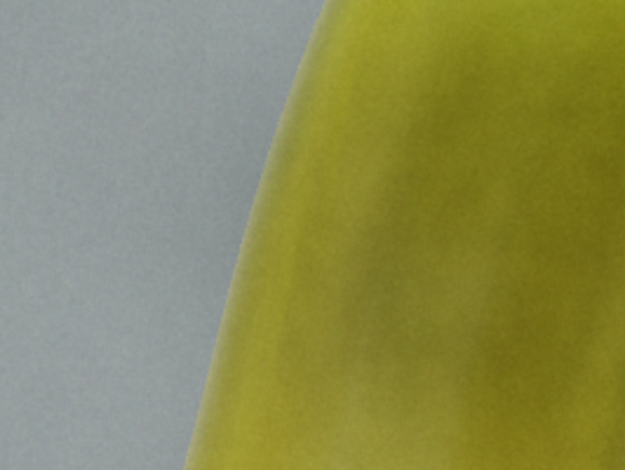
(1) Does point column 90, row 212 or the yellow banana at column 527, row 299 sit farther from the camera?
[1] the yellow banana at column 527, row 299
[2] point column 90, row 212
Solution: [2] point column 90, row 212
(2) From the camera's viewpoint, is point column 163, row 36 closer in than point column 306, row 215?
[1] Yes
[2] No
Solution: [2] No
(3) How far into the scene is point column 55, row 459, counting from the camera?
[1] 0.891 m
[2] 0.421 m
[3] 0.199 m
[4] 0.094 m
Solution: [3] 0.199 m
